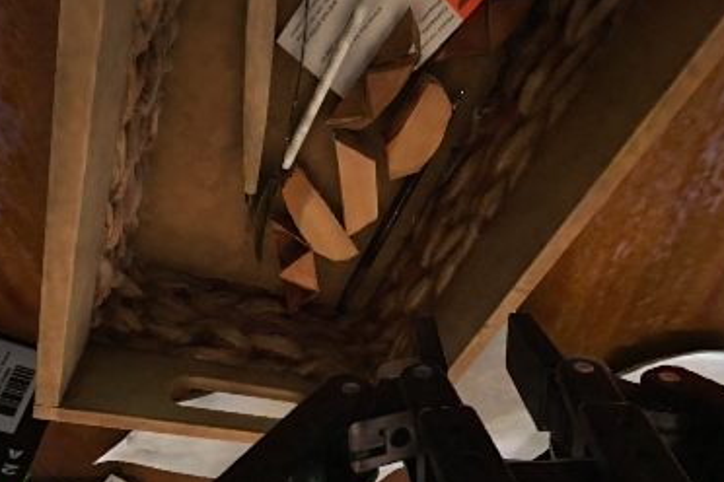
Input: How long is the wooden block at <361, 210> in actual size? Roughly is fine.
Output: 0.05 m
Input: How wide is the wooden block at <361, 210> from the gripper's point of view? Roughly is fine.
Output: 0.02 m
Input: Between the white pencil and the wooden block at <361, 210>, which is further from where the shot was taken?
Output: the wooden block
